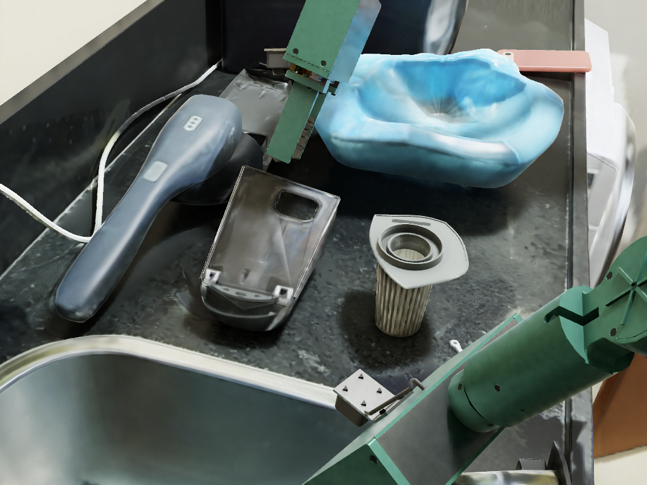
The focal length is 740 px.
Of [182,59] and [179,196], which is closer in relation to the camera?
[179,196]

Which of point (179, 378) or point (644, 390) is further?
point (644, 390)

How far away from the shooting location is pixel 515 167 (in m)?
0.804

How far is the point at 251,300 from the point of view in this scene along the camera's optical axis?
667 mm

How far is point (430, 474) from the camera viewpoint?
37.9 cm

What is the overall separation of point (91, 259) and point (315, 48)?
28.6 centimetres

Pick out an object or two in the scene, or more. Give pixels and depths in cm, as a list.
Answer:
- white cable (59, 230): 67.8 cm
- blue plastic bag (417, 130): 80.3 cm
- blue-grey handheld vacuum (250, 106): 98.0 cm
- pink phone (554, 57): 122.8 cm
- translucent dark dust container (238, 263): 69.6 cm

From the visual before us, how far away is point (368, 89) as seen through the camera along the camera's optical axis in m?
0.884

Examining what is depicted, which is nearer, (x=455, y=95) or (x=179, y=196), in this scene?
(x=179, y=196)

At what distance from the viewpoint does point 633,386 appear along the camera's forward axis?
155.8 cm

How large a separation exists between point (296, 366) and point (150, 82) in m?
0.493

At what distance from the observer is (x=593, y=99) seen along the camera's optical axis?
1.309 m

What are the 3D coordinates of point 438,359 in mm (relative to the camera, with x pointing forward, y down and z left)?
(698, 110, -109)

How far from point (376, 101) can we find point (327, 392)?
392 mm

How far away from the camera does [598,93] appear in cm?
133.9

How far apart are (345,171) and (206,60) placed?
0.356 metres

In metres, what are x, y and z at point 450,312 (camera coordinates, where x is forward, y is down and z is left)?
(0.750, 0.072, -0.129)

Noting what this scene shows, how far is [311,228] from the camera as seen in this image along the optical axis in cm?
72.2
